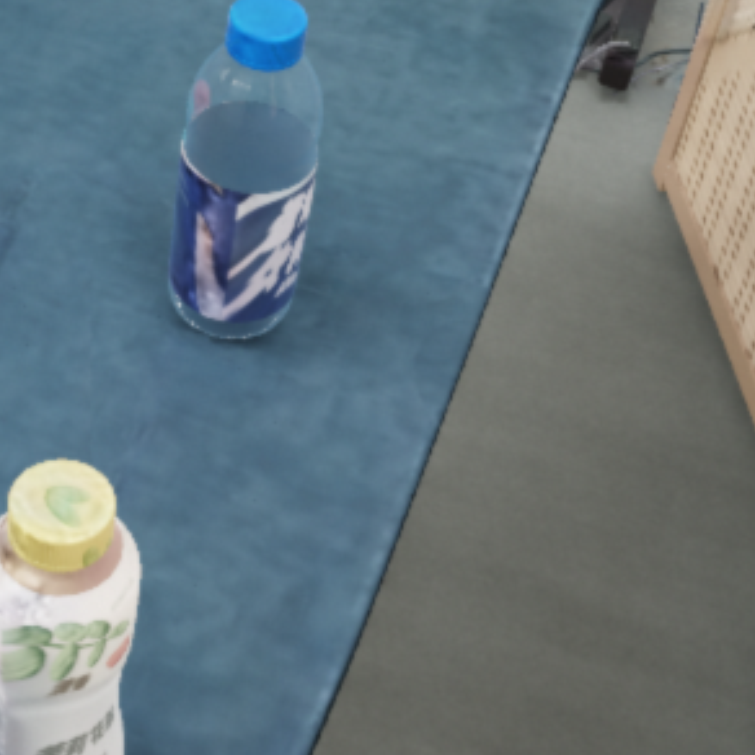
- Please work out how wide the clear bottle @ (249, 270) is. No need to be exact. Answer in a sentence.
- The real width of the clear bottle @ (249, 270) is roughly 7 centimetres.
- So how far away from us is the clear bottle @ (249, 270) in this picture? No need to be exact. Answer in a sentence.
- The clear bottle @ (249, 270) sits 101 centimetres from the camera.
